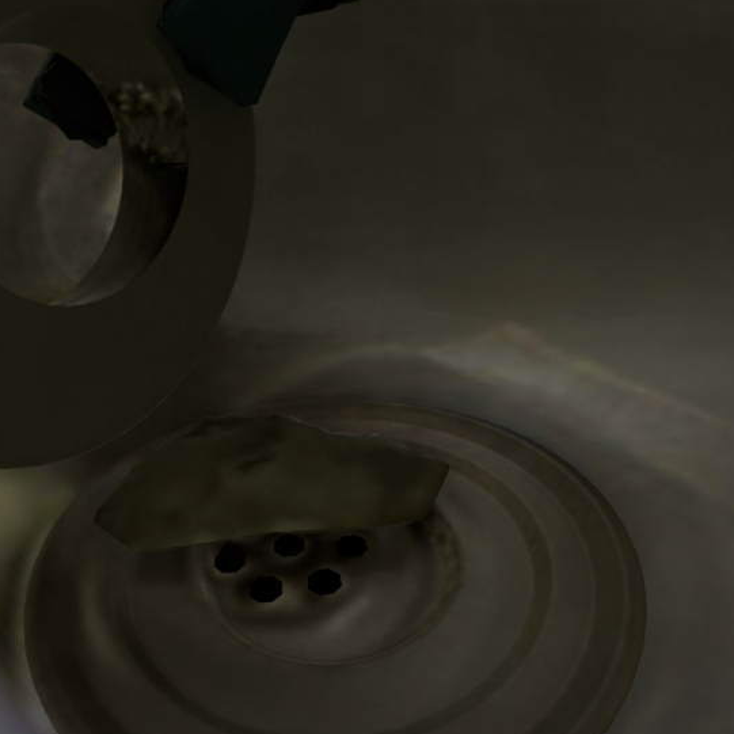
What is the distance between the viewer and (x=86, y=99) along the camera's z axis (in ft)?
0.23

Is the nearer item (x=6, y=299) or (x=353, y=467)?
(x=6, y=299)

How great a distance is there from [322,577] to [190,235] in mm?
69

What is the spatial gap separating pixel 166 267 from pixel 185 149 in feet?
0.07

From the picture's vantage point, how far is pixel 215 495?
0.270ft

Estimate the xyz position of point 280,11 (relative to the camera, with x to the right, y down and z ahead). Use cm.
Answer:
(-1.7, -6.9, 6.5)

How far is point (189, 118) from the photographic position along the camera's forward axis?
64mm

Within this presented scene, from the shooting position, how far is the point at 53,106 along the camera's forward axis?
0.07m

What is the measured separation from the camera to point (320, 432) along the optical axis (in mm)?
105

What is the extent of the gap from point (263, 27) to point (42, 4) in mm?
42

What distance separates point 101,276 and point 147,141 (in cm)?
2.7

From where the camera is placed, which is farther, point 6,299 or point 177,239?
point 177,239

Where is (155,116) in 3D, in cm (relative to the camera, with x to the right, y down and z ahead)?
(-3.8, -4.6, 6.5)

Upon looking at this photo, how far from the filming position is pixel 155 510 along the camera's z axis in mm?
76

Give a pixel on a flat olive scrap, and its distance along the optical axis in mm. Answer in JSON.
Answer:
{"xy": [296, 495], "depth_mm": 84}

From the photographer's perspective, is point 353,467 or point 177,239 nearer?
point 177,239

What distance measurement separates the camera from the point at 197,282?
7.5 cm

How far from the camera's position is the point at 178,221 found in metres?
0.07
